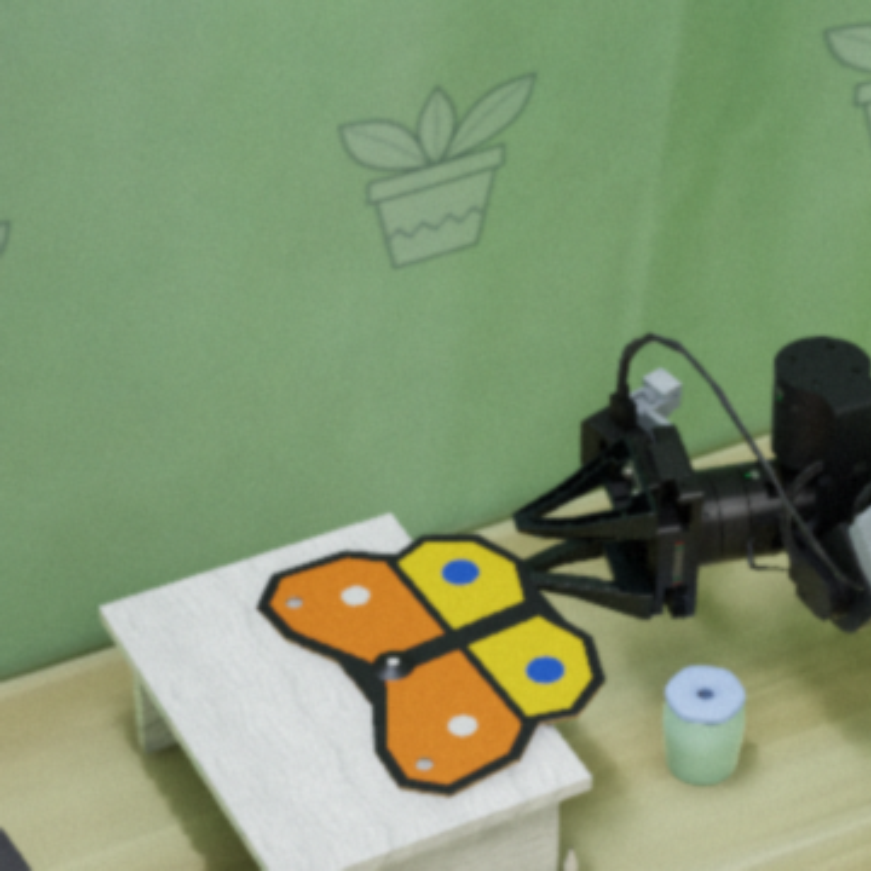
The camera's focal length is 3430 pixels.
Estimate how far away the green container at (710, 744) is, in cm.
197.9
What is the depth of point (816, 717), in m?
2.068
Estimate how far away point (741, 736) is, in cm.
200.7
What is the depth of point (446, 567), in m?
1.991
